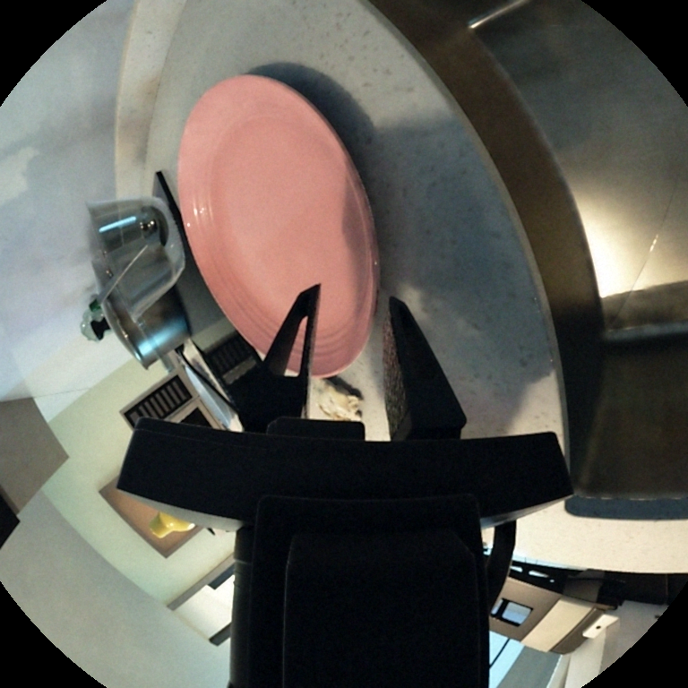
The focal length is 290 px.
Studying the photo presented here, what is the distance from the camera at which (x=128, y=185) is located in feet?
0.977

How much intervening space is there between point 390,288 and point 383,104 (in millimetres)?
88

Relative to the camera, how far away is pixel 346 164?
8.7 centimetres

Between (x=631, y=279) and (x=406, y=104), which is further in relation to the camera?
(x=631, y=279)

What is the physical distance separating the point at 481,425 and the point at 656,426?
6.59 inches

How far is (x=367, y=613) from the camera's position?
0.076 ft

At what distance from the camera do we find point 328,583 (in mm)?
26

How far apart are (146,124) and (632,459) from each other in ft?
1.867

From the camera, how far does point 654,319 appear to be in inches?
6.91

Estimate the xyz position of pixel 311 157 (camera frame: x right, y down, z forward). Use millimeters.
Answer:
(-16, -92, 121)

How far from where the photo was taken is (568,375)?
0.123 meters

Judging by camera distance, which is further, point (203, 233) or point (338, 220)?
point (203, 233)

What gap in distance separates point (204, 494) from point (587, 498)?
0.752 ft

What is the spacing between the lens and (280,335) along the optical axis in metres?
0.092

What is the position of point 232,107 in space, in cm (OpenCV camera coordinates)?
(-6.5, -13.9, 12.0)

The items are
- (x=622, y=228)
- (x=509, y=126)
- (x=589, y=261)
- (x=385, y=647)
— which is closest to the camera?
(x=385, y=647)

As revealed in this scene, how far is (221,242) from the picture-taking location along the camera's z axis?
224 mm
